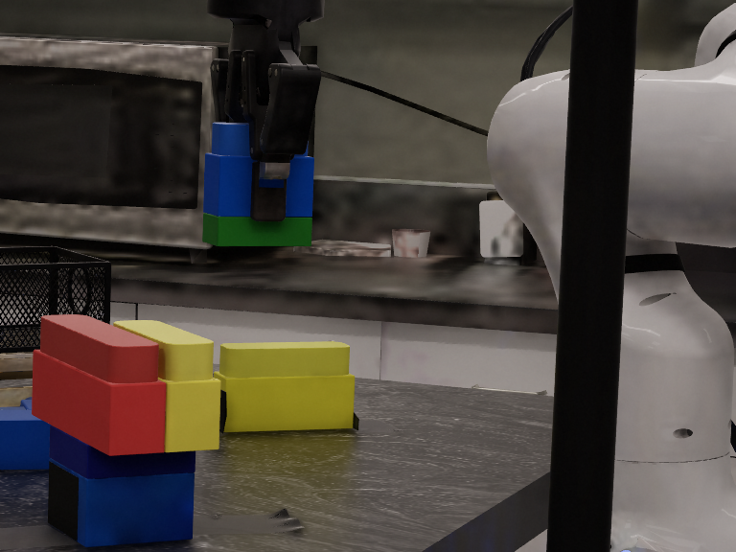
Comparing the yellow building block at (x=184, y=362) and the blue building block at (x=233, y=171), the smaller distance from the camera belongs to the yellow building block.
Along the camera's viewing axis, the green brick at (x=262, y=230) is 1.47 meters out.
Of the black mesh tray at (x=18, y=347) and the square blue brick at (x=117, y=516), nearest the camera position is the square blue brick.
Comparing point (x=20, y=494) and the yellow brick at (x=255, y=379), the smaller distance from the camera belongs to point (x=20, y=494).
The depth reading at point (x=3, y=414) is 1.48 meters.
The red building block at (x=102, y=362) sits 1.24 meters from the camera.
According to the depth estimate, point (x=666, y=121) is 1.44 meters from the camera.
